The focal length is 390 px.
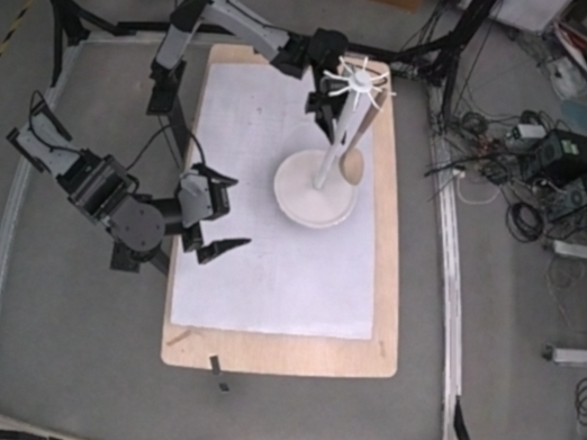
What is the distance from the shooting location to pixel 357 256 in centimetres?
99.7

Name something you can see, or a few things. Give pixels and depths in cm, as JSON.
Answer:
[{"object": "white hook stand", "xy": [316, 185], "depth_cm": 94.0}, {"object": "ladle", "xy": [355, 163], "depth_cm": 86.1}]

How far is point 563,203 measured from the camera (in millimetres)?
1709

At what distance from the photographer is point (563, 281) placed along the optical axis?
1739mm

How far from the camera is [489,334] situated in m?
1.61

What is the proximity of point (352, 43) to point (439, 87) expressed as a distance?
53.6cm

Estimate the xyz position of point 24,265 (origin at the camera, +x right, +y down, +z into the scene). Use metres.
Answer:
(-1.247, 0.189, 1.499)

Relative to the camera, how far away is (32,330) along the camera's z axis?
4.636 feet

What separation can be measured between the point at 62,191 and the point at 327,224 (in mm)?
1375

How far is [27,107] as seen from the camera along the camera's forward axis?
1756 millimetres

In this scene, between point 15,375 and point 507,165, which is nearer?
point 15,375

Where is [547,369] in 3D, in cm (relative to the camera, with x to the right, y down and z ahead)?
(128.4, 74.0, 157.7)

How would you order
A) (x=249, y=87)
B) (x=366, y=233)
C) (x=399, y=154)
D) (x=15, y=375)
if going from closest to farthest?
(x=366, y=233), (x=249, y=87), (x=15, y=375), (x=399, y=154)

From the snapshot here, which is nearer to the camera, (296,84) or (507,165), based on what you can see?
(296,84)

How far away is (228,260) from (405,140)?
1282 mm

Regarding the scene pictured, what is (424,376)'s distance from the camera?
152.5cm

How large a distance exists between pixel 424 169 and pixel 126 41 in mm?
1749

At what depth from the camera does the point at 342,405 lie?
4.785 feet
